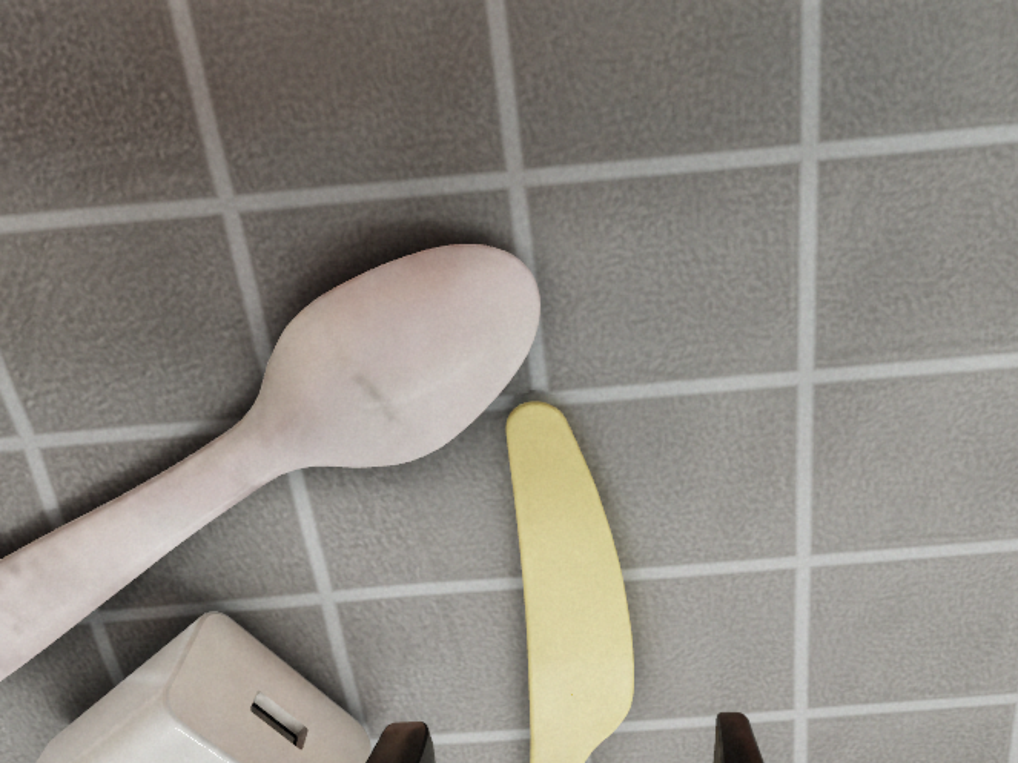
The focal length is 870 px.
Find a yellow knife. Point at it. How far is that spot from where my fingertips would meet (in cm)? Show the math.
Where the fingertips would meet: at (573, 757), depth ≈ 13.9 cm
Yellow knife: at (561, 554), depth ≈ 16.7 cm
Ahead = object depth - fingertip depth = 16.7 - 13.9 = 2.8 cm
Right of the fingertips ≈ -0.3 cm
Down from the fingertips ≈ -2.8 cm
Straight-line distance = √(ahead² + right² + down²) = √(2.8² + (-0.3)² + (-2.8)²) = 4.0 cm
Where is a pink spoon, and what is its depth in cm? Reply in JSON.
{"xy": [418, 376], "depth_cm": 14.3}
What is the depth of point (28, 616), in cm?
17.0
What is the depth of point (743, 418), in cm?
16.1
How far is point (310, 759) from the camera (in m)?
0.17
